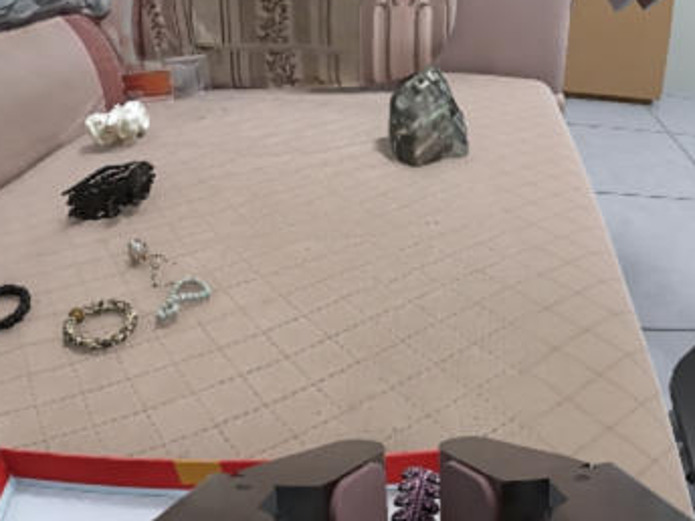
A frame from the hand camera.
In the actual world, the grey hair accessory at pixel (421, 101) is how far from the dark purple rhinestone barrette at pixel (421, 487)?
53.7 cm
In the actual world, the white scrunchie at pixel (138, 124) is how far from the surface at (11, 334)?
40.2 cm
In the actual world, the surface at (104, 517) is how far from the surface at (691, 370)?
54.9 cm
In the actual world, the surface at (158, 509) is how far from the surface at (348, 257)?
27.9 cm
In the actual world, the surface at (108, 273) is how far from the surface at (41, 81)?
46.2 cm
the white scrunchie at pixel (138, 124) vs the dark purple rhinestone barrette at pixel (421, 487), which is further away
The white scrunchie
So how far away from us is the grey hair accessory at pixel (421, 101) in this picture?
65.5 cm
